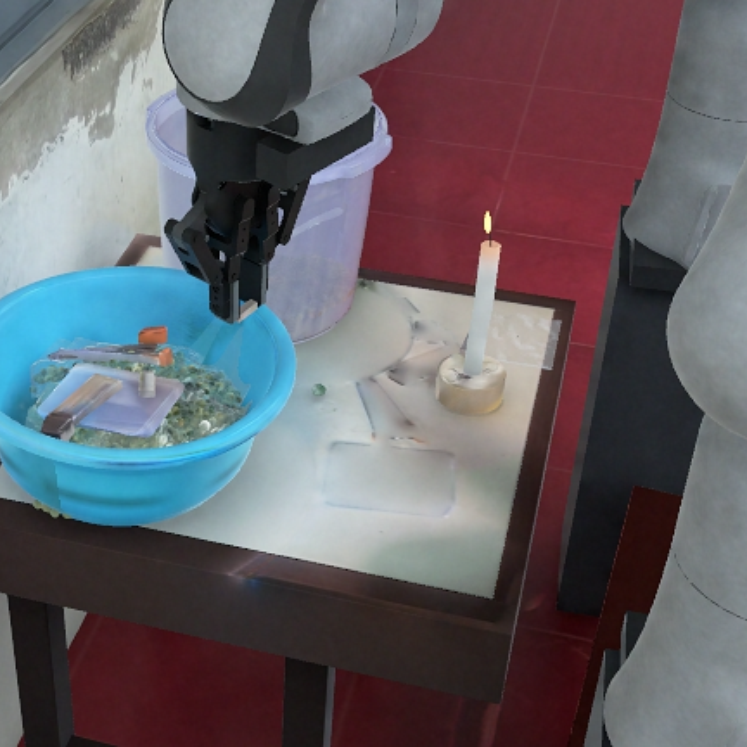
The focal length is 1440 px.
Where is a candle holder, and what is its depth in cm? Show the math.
Position in the image: (471, 379)
Opposite edges: (465, 413), (494, 240)
Apparent span = √((494 - 465)² + (413 - 240)²) = 175 px
Physical span ≈ 14.2 cm
Distance = focal length × physical span / apparent span = 1440 × 14.2 / 175 = 116.8 cm
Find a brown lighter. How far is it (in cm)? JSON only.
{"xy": [64, 424], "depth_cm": 100.5}
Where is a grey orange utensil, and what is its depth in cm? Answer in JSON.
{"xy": [147, 357], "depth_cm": 109.2}
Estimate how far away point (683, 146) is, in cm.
127.1
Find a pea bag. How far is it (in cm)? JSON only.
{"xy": [210, 379], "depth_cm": 109.9}
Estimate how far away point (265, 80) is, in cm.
77.1
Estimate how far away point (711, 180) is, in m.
1.259
